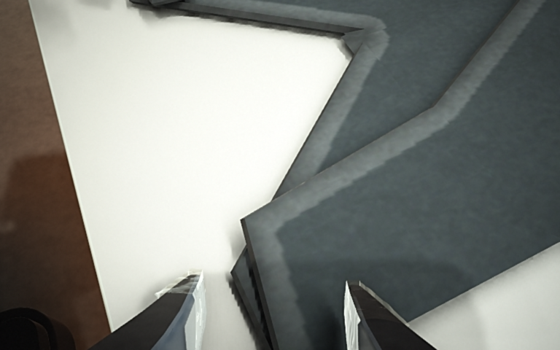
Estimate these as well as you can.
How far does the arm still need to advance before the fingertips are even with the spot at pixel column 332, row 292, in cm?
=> Looks like 0.7 centimeters.
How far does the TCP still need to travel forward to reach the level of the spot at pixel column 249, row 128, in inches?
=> That'd be 2.2 inches.
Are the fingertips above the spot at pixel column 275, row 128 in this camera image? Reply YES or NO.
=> NO.
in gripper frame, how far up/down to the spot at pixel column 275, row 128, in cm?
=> Move 2.2 centimeters up.
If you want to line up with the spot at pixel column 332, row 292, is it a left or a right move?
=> Right, no doubt.
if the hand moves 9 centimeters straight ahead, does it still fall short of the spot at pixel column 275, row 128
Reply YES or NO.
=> NO.
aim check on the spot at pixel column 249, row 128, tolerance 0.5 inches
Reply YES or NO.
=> NO.
